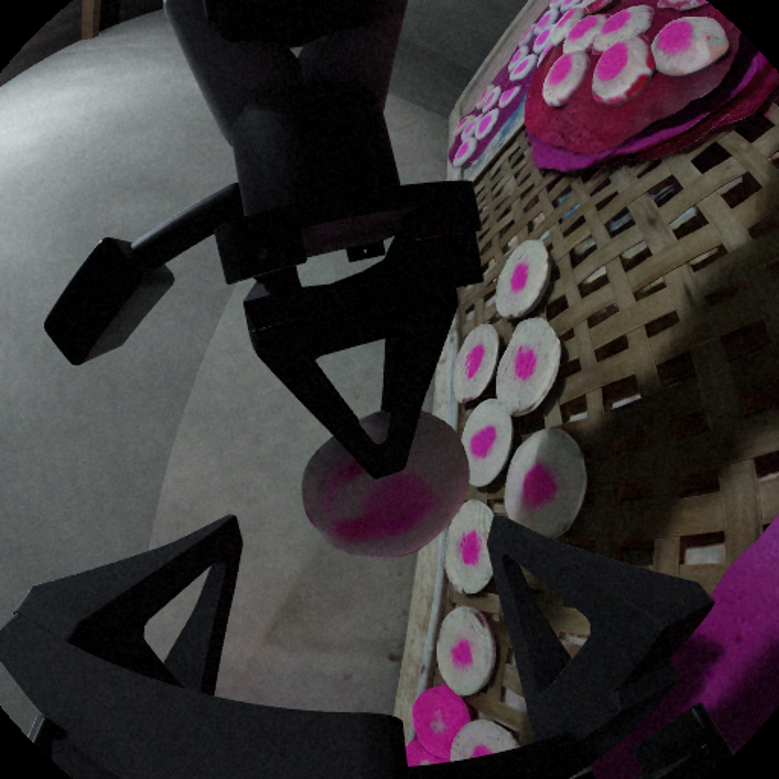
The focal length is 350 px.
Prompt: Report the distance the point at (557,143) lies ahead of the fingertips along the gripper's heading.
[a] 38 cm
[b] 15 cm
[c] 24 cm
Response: [c]

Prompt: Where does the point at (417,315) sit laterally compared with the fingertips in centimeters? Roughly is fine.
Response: 2 cm right

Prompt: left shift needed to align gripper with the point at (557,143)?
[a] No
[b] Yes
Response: [a]

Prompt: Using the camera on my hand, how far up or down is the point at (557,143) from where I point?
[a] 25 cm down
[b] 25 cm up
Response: [b]

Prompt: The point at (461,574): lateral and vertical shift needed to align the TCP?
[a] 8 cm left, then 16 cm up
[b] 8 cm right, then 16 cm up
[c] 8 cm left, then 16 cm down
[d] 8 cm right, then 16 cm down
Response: [d]

